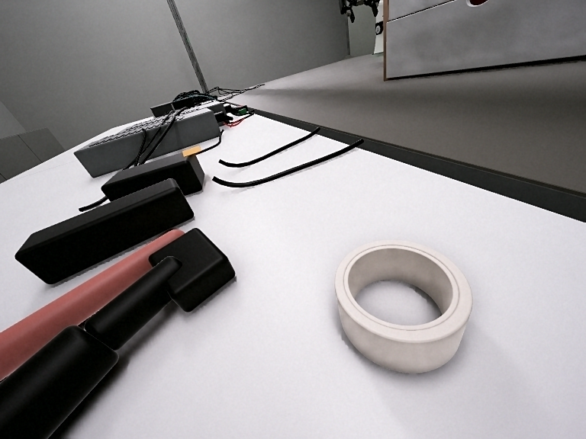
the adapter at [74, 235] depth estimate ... 152 millimeters
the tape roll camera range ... 63 millimeters
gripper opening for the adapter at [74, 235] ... 39 millimeters
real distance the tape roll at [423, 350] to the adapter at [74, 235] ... 204 millimeters
